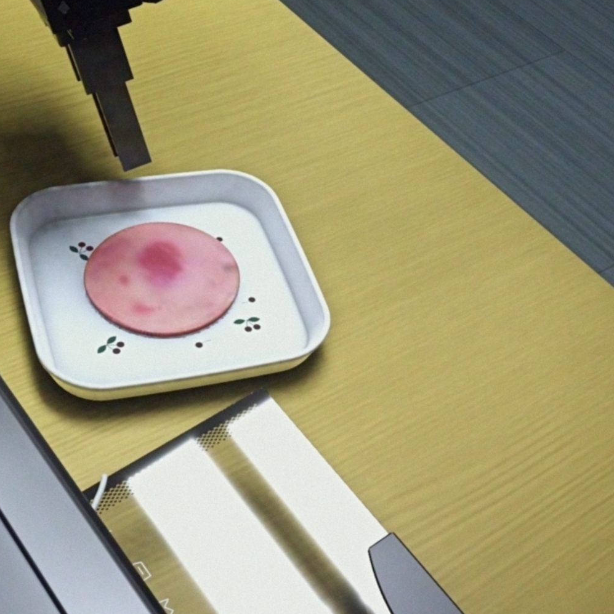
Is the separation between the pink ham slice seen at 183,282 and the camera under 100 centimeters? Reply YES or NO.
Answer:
YES
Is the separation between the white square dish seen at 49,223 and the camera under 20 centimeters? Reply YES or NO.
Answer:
NO
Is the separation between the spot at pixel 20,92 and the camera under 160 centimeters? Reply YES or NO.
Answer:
YES
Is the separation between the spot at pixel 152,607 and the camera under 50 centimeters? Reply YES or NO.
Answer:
YES
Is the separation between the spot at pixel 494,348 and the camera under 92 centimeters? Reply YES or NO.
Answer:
YES
